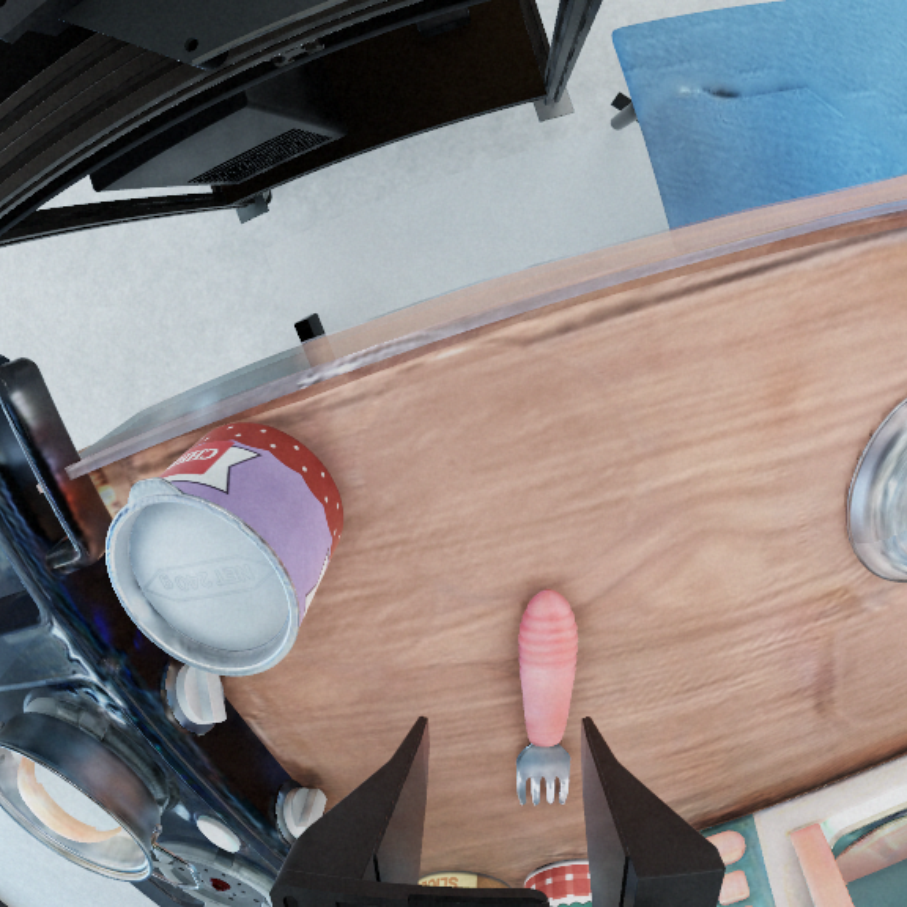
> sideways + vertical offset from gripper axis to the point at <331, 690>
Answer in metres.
Move 0.078 metres left and 0.020 metres down.
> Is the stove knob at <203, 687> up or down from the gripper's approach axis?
Move the gripper down.
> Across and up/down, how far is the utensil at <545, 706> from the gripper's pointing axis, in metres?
You'd move 0.015 metres right and 0.014 metres down.
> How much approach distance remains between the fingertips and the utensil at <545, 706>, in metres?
0.045 metres more.
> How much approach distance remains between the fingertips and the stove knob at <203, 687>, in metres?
0.041 metres more.
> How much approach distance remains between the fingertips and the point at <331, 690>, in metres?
0.064 metres more.
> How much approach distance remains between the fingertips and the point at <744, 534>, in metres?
0.036 metres more.
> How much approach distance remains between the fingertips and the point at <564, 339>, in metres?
0.014 metres more.
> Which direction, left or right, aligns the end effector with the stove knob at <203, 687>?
Pretty sure it's left.
